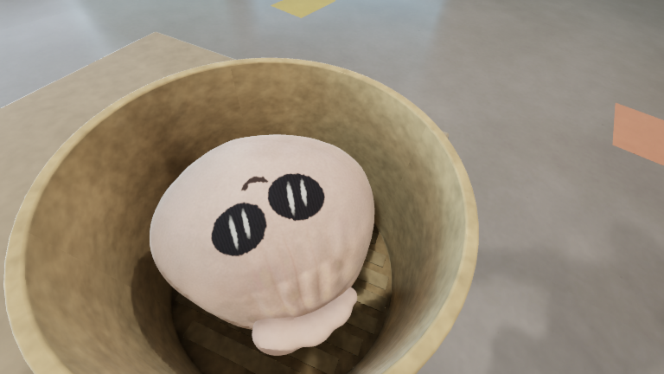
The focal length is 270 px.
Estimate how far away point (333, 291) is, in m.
0.10
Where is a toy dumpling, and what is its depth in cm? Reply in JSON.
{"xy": [239, 203], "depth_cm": 8.5}
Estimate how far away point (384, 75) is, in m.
1.60
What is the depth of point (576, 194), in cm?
116.3
